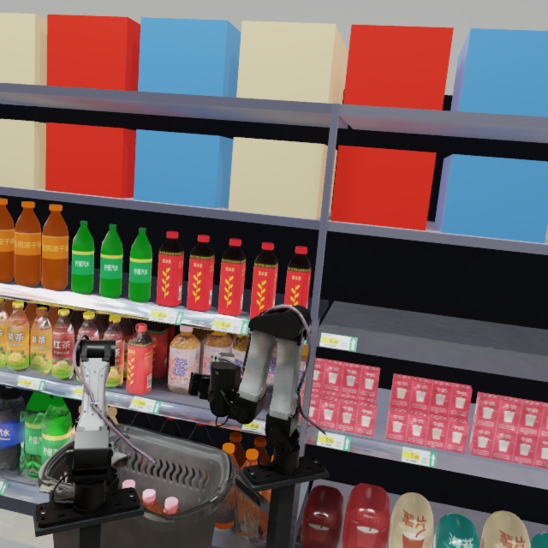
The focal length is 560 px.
(1) Is it more than 3 m from the camera to the surface at 267,257?
Solution: No.
(2) please estimate depth for the dark red container at 320,532
Solution: 1.65 m.
(3) Is the gap between the camera and the bottle at 267,259 smaller than 1 m?
Solution: No.
(4) the surface at 99,452 further from lens than the surface at 63,375
Solution: No.
